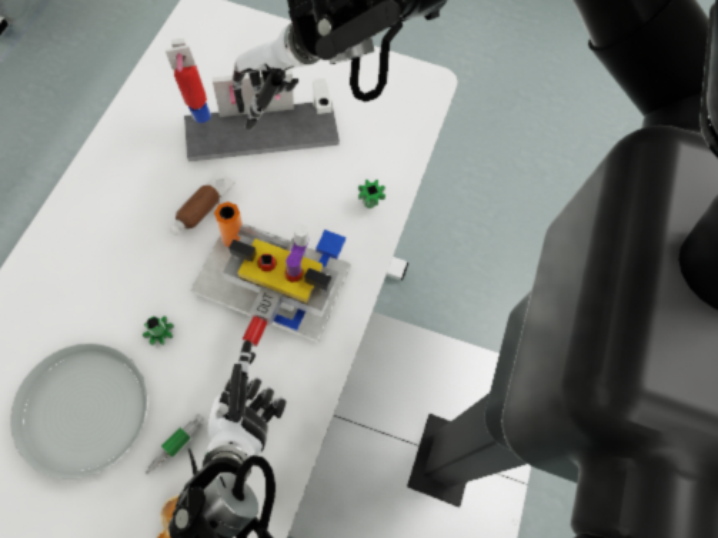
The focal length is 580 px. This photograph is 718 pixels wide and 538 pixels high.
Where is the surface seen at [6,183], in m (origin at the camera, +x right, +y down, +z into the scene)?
(-1.122, -0.274, 1.770)

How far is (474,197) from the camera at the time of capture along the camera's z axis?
189.1 centimetres

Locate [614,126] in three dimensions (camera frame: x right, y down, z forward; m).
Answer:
(0.859, -0.487, 2.056)

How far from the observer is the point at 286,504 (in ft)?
2.551

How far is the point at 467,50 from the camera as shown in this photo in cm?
214.8

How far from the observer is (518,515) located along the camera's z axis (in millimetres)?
1486

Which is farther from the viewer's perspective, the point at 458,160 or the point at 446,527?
the point at 458,160

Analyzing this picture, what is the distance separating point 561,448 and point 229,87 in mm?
751

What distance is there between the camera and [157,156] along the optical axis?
0.988 meters

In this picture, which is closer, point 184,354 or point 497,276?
point 184,354

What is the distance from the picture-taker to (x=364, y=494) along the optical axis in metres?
1.471

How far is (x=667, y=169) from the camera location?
50.6 cm

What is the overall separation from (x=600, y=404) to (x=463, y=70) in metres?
1.867

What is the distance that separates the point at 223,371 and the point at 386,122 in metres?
0.529

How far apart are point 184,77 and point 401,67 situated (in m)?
0.430

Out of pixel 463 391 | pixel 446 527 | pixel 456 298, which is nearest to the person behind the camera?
pixel 446 527

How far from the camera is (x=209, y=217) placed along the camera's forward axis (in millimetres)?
947
